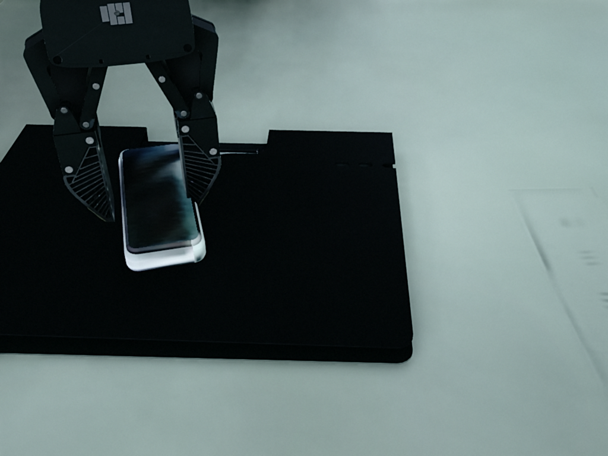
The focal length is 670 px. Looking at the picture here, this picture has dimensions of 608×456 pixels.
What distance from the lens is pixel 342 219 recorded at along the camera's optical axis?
19.52 inches

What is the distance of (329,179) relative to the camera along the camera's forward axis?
0.534m

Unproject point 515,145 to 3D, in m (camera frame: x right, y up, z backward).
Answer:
(0.191, 0.074, -0.604)

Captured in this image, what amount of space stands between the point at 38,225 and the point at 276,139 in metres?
0.206

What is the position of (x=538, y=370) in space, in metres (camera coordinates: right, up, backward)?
(0.142, -0.086, -0.405)

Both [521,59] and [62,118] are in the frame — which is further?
[521,59]

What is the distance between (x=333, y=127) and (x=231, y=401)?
0.319 metres

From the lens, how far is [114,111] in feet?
2.154

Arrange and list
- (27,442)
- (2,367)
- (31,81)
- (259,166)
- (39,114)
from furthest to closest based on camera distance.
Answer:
(31,81) > (39,114) > (259,166) > (2,367) > (27,442)

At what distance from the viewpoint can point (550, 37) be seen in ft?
2.594

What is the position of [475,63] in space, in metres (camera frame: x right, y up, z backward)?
(0.189, 0.180, -0.736)

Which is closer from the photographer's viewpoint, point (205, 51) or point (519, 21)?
point (205, 51)

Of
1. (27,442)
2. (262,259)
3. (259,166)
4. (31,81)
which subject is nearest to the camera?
(27,442)

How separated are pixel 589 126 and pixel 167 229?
425 millimetres

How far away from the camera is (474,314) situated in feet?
1.448

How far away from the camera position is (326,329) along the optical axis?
41.6 centimetres

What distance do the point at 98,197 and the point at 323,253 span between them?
0.507 ft

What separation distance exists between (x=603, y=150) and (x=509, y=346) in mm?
267

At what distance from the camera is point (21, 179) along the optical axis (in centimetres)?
53.5

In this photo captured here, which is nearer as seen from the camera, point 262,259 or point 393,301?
point 393,301

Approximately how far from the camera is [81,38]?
0.344 metres

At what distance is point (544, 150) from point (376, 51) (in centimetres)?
24.7

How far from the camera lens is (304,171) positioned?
0.542 m
